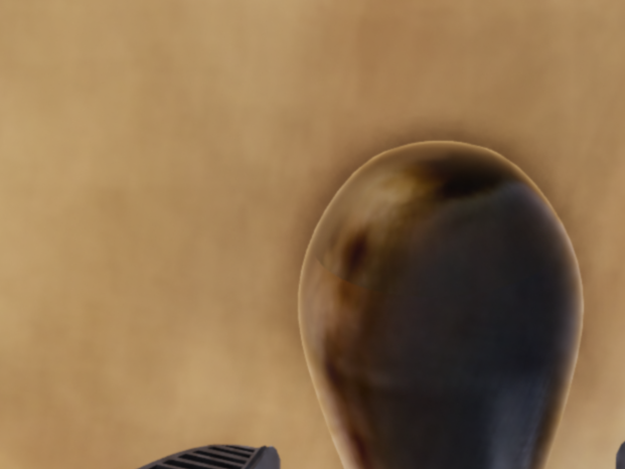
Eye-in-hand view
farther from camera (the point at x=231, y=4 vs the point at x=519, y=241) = The point at x=231, y=4.
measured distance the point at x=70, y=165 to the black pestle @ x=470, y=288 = 3 in.
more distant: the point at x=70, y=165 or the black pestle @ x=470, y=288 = The point at x=70, y=165.
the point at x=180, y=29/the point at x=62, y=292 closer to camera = The point at x=180, y=29.
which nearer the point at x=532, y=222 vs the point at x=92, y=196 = The point at x=532, y=222.
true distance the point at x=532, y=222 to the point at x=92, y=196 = 3 in.
